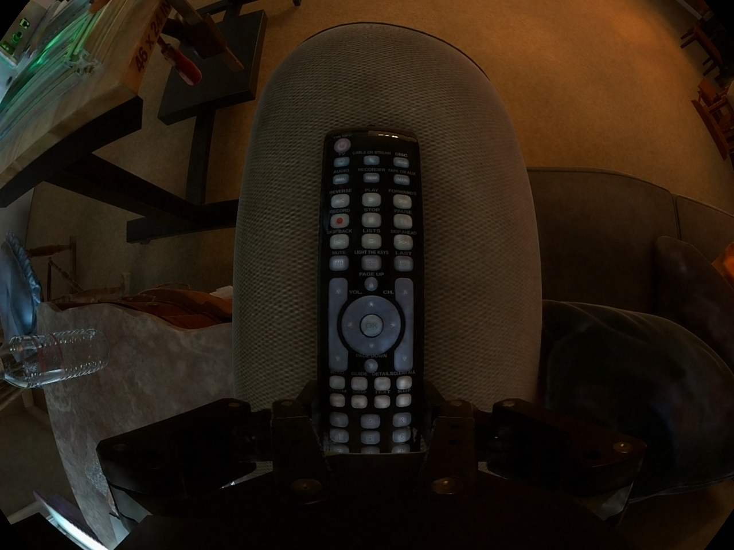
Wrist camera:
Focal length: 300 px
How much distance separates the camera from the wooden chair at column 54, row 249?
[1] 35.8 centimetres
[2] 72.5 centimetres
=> 2
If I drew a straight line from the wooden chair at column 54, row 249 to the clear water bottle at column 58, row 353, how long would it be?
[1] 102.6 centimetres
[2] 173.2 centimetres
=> 1
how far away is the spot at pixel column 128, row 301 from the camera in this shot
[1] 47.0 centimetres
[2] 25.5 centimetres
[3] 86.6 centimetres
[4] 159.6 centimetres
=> 1
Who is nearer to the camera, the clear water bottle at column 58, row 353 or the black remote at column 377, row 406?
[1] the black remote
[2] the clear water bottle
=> 1
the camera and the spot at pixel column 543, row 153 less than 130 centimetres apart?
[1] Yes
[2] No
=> 1
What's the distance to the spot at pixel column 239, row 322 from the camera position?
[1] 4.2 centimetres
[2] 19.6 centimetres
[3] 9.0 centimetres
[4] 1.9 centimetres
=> 2
